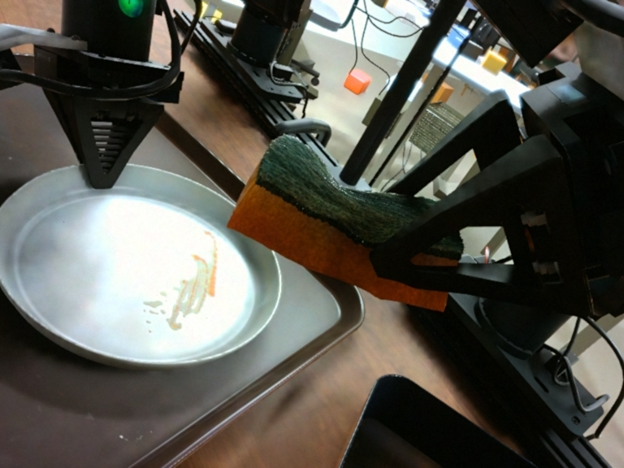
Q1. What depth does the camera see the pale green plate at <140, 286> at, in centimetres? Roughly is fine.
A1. 34 cm.

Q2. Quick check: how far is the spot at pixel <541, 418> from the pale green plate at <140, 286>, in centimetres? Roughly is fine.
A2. 34 cm.

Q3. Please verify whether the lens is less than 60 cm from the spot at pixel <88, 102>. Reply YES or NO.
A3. YES.

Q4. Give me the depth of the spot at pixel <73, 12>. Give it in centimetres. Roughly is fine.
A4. 33 cm.

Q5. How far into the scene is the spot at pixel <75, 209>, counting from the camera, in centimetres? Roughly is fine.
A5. 37 cm.

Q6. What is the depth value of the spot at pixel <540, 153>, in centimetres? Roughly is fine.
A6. 15 cm.

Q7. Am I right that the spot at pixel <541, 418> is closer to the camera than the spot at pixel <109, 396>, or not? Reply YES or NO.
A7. NO.

